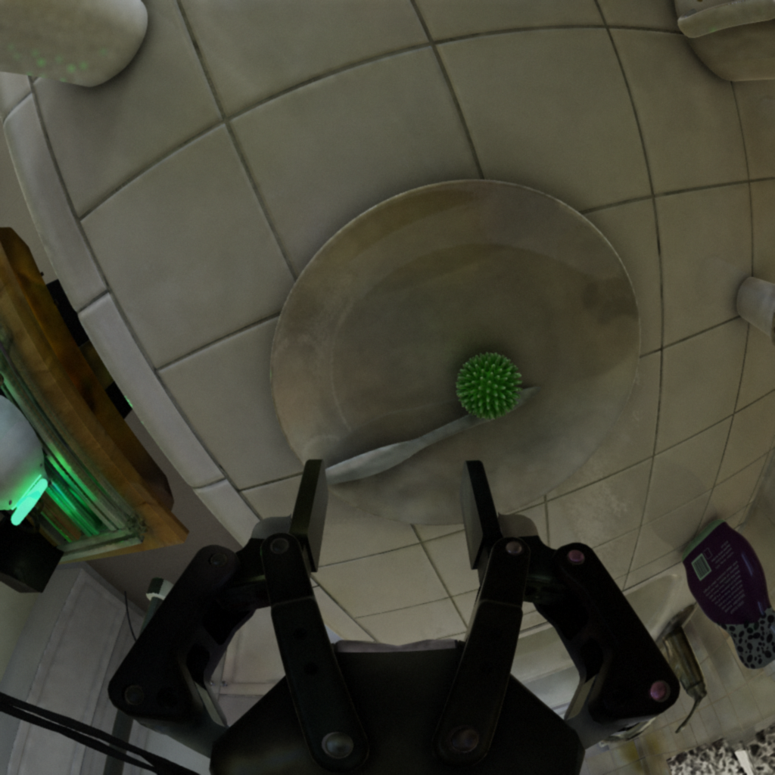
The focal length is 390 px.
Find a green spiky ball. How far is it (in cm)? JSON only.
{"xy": [495, 380], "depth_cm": 19.6}
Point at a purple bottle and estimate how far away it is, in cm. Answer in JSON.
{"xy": [734, 598], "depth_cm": 28.0}
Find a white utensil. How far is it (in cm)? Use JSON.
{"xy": [390, 454], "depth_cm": 22.7}
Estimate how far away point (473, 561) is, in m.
0.117
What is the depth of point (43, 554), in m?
0.465
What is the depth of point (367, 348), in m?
0.213
